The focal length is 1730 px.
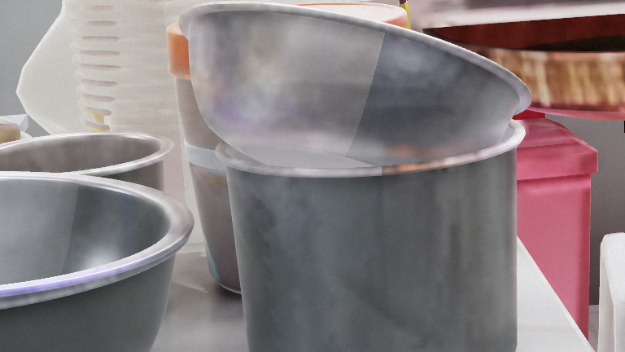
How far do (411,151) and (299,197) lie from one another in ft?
0.187

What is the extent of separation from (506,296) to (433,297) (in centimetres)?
5.1

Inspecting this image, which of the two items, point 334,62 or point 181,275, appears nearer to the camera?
point 334,62

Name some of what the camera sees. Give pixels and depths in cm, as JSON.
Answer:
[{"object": "steel bowl", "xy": [101, 213], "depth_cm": 92.4}]

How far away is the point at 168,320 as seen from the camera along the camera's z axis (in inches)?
38.57

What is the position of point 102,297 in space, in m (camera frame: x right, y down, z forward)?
(-0.094, 0.054, 0.775)

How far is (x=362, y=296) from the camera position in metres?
0.804

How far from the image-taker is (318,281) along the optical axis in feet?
2.652

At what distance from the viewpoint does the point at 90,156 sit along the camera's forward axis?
1.082 metres

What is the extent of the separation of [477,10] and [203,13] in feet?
6.349

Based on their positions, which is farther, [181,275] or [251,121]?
[181,275]

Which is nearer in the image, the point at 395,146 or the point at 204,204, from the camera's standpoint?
the point at 395,146

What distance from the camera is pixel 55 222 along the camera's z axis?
0.938m

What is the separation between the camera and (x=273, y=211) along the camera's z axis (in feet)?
2.664

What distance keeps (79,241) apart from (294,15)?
0.225 meters

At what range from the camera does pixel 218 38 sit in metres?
0.795

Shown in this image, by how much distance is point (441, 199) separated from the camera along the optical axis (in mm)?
799

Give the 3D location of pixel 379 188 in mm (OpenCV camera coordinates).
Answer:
(31, 6, 790)
